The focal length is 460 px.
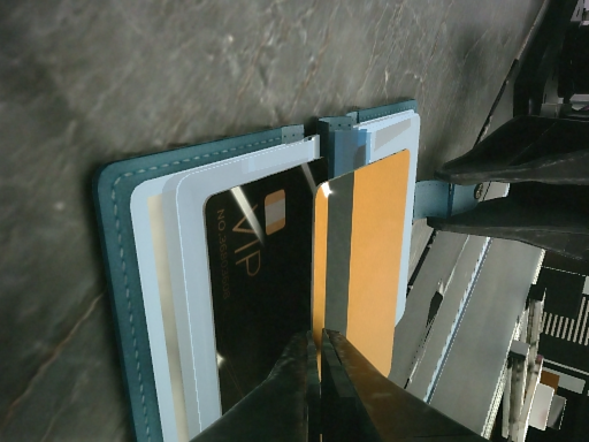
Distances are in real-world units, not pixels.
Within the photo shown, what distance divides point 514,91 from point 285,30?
1.087ft

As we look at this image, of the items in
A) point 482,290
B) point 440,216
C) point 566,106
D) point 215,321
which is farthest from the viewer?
point 482,290

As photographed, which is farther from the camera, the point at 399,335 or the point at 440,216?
the point at 399,335

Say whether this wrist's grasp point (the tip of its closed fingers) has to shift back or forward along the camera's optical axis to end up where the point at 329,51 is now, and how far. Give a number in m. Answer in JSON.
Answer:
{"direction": "forward", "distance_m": 0.042}

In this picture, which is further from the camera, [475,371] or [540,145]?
[475,371]

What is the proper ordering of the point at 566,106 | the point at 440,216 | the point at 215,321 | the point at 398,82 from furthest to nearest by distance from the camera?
1. the point at 566,106
2. the point at 440,216
3. the point at 398,82
4. the point at 215,321

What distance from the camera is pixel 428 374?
1.092 feet

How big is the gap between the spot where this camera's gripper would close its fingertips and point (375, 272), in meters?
0.037

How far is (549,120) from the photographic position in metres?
0.253

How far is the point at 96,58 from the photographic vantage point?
0.284 feet

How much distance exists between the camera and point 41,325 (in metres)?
0.088

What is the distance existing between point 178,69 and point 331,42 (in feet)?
0.221

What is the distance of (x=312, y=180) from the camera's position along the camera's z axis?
138 millimetres

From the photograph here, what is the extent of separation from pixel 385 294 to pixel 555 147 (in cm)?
16.7

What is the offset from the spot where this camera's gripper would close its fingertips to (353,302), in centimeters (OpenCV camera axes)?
(1.3, -0.2, 2.1)

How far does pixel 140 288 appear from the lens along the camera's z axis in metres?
0.101

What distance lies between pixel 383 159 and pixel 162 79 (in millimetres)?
62

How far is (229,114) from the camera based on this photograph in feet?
0.390

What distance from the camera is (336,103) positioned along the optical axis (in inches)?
6.36

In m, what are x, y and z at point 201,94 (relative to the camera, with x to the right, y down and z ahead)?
(-0.022, -0.030, 0.110)

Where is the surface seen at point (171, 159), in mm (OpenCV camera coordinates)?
(-27, -14, 102)

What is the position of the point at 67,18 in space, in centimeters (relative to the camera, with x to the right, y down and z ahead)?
(-4.0, -3.6, 8.1)

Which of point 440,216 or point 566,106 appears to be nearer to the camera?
point 440,216

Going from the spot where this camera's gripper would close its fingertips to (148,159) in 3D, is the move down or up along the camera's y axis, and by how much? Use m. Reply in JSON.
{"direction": "up", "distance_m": 0.038}

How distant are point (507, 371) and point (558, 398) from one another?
25.9cm

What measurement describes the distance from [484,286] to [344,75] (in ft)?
1.130

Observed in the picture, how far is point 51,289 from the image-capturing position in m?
0.088
